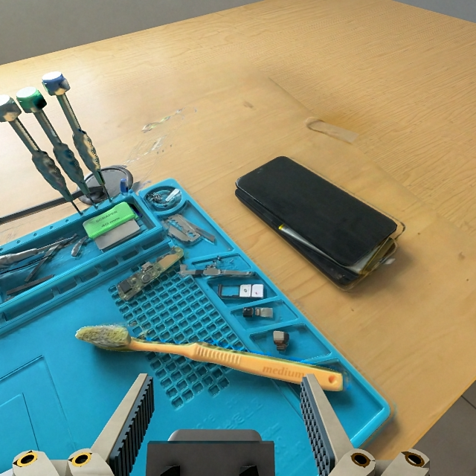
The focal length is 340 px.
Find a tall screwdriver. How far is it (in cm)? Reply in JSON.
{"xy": [30, 101], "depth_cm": 24.2}
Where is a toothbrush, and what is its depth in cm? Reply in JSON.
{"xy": [331, 378], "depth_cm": 23.1}
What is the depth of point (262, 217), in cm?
34.0
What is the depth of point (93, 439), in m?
0.22
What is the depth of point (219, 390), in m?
0.24
